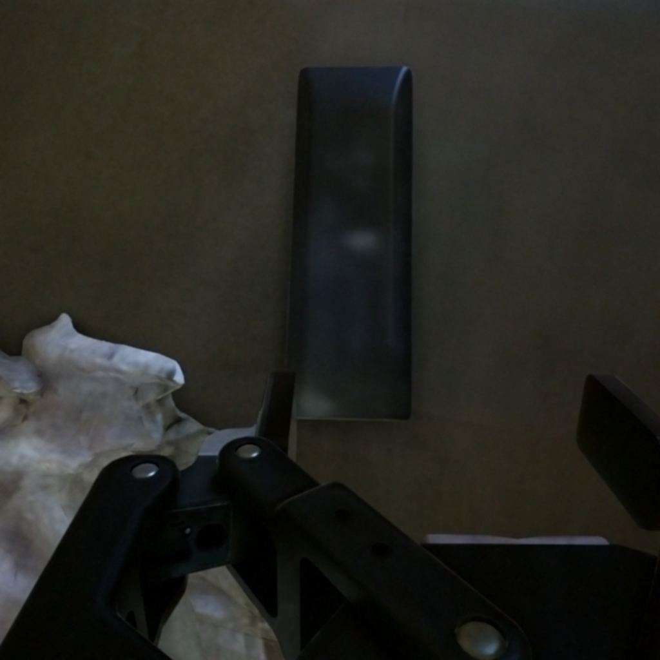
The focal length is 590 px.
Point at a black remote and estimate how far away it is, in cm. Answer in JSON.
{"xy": [332, 240], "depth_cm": 24.6}
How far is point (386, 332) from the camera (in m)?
0.24
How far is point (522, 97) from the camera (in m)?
0.30
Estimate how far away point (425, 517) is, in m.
0.28
